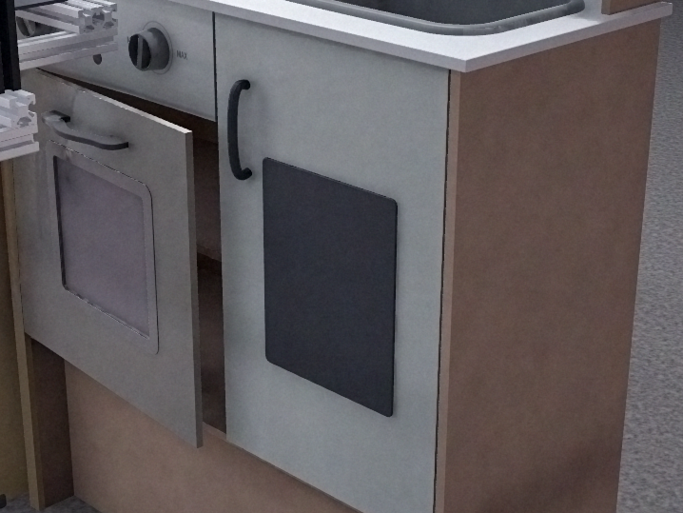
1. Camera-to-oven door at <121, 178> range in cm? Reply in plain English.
The distance from the camera to the oven door at <121, 178> is 138 cm.
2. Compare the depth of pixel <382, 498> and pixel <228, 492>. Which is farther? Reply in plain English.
Between pixel <382, 498> and pixel <228, 492>, the more distant from the lens is pixel <228, 492>.
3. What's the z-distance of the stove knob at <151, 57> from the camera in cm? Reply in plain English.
The stove knob at <151, 57> lies at roughly 130 cm from the camera.
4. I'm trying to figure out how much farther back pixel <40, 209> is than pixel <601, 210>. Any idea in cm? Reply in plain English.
The range offset of pixel <40, 209> beyond pixel <601, 210> is 27 cm.
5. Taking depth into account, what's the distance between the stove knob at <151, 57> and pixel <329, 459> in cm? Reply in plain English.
distance from the stove knob at <151, 57> to pixel <329, 459> is roughly 40 cm
